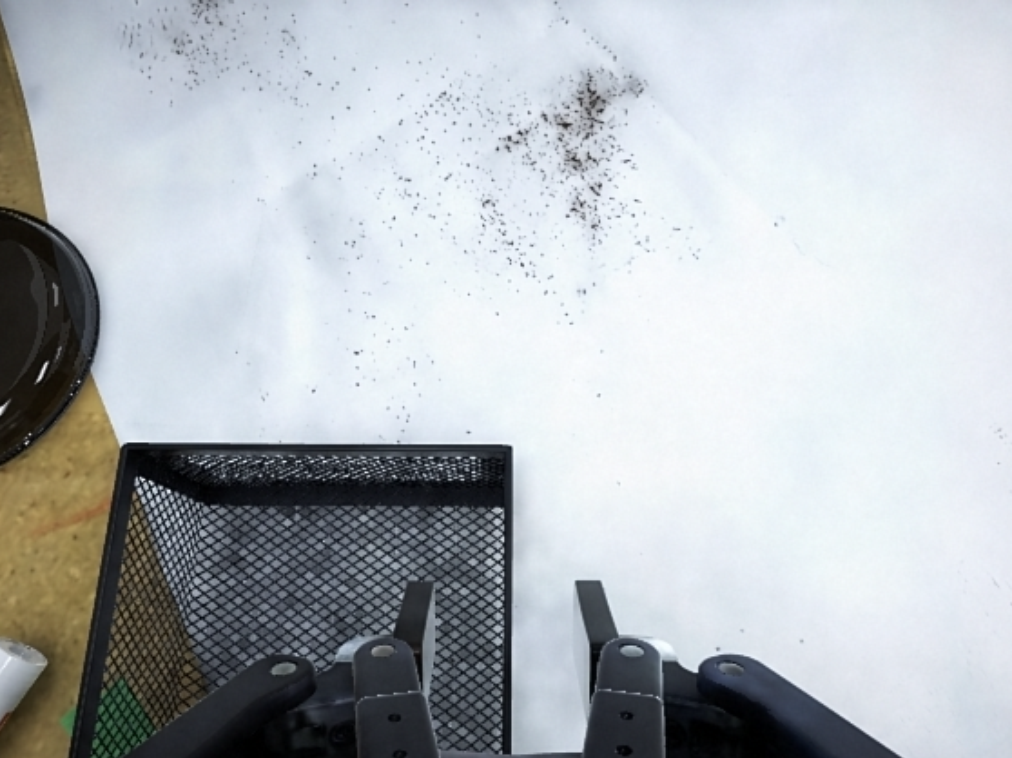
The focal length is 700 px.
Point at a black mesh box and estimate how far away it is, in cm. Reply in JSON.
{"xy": [254, 494], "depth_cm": 25.3}
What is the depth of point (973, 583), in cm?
24.7
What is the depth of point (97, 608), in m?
0.184
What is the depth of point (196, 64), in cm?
32.1
